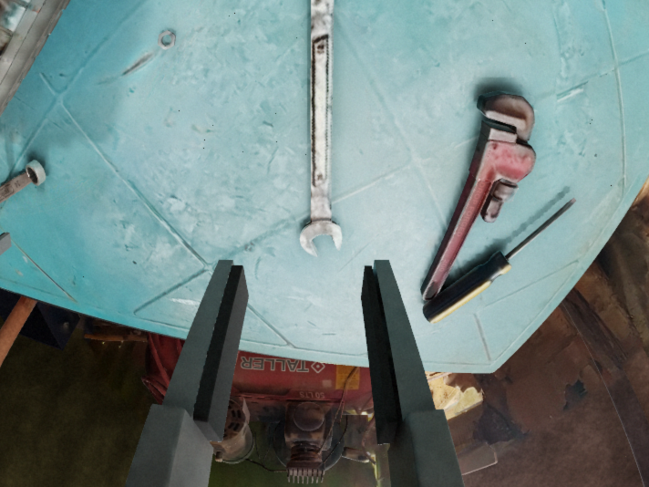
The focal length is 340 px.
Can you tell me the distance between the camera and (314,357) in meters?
0.36

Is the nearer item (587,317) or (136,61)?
(136,61)

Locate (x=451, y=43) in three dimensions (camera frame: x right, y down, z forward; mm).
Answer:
(78, -122, 172)

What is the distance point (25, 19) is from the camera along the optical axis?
0.08 metres

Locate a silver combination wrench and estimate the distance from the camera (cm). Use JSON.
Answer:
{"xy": [322, 35], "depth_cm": 16.6}

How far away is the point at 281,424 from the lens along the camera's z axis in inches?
42.14

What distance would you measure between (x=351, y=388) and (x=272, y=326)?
785mm

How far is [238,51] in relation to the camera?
177 millimetres

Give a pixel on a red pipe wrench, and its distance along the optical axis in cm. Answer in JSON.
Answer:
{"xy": [483, 190], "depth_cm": 21.9}

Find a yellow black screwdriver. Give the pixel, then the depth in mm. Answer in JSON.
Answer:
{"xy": [469, 284], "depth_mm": 268}

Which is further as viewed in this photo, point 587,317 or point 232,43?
point 587,317

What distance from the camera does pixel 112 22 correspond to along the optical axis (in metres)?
0.16

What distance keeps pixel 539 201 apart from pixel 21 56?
34.5cm

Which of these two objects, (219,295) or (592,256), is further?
(592,256)

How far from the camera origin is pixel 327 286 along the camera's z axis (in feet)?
0.96

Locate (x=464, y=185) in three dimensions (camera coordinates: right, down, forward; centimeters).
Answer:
(10.3, -4.3, 23.2)

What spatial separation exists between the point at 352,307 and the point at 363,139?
159 mm

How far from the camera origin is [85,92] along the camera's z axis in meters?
0.18

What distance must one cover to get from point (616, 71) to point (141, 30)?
336 mm

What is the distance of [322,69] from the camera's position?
17.9cm
